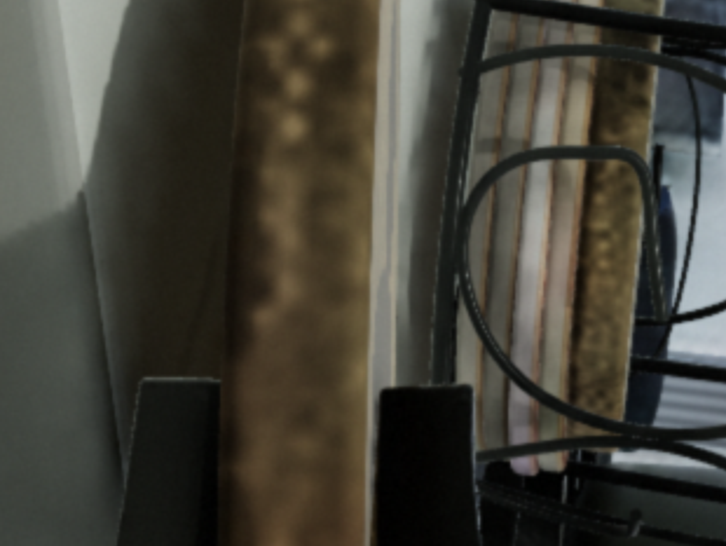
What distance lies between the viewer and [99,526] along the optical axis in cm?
14.7

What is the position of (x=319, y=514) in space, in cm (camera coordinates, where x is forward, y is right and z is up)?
(11.6, -0.3, -1.6)

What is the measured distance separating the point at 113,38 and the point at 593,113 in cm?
17.7

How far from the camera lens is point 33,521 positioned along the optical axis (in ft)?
0.49

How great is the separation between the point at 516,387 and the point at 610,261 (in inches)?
1.11

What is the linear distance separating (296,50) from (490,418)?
198 mm

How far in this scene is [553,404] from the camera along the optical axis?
29.0cm

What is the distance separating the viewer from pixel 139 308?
14.1cm

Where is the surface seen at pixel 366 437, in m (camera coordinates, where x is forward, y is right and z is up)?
(0.116, 0.000, -0.011)

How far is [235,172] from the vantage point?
11.7cm

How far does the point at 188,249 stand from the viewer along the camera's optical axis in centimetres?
15.5

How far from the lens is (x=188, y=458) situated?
0.13 metres

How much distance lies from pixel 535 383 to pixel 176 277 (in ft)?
0.52

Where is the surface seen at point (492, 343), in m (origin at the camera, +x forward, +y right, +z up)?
(0.288, 0.022, -0.012)

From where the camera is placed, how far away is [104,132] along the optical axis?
4.99 inches

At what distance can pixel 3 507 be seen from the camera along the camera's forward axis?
0.484ft
